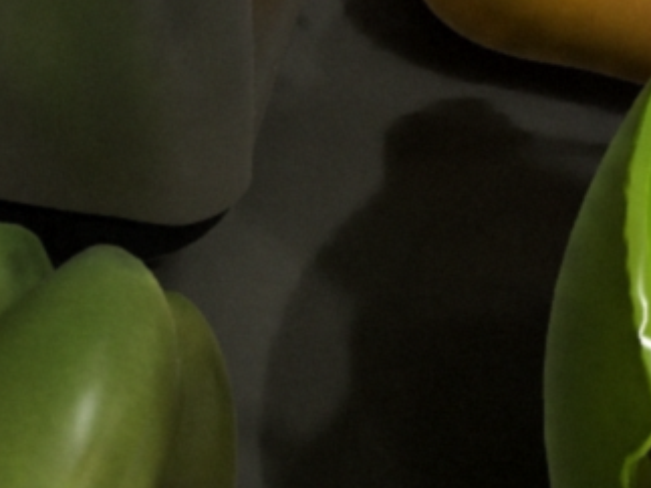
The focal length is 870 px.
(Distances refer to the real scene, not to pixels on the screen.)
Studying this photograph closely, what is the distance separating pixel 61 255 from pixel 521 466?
0.113m

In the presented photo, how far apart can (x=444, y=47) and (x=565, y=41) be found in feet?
0.131

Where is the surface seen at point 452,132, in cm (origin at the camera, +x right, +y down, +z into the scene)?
(3.5, -3.2, 25.4)

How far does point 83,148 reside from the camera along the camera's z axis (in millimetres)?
153

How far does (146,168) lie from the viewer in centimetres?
15.8

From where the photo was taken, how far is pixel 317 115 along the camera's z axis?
0.818 ft

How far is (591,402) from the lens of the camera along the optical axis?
128 millimetres

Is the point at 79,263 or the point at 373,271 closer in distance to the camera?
the point at 79,263

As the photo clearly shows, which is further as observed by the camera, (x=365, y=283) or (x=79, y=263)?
(x=365, y=283)

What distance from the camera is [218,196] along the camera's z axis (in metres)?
0.173

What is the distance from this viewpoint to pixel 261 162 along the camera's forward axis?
0.237m

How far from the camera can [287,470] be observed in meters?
0.193

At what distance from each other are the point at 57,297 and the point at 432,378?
0.367ft

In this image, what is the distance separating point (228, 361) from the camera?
204mm

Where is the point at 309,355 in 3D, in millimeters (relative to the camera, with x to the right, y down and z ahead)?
(-4, 27, 209)

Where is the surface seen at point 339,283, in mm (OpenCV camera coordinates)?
(3, 10, 221)

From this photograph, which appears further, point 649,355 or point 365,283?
point 365,283

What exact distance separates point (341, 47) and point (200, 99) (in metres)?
0.125

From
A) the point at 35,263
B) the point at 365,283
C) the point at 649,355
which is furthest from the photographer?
the point at 365,283

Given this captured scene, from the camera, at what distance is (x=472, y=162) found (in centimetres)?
24.9

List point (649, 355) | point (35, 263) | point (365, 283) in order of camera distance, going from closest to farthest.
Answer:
point (649, 355)
point (35, 263)
point (365, 283)

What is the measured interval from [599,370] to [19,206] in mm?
113

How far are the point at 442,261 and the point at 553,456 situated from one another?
8.8cm
